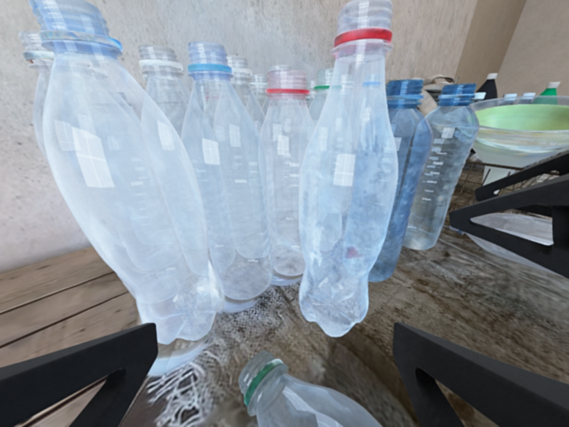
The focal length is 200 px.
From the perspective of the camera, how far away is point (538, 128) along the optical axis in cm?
36.1

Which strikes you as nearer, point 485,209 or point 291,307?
point 485,209

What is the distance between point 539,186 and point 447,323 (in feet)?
0.452

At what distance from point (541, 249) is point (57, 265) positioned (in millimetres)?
514

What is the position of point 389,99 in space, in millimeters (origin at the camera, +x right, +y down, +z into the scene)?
(88, -92, 157)

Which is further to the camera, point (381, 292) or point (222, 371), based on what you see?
point (381, 292)

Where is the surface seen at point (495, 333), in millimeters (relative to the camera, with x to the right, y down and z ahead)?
(194, 110, 169)

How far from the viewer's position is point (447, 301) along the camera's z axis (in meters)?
0.201

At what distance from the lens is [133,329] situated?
0.232 feet

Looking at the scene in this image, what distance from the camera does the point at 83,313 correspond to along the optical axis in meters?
0.221

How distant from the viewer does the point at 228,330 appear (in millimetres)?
191

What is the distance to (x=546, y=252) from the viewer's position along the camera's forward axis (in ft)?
0.409

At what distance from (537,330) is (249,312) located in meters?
0.271

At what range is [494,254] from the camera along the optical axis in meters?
0.259

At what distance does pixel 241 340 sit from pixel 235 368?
0.022 meters

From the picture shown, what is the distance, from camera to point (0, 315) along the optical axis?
0.737 ft

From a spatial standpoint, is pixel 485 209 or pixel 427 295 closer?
pixel 485 209
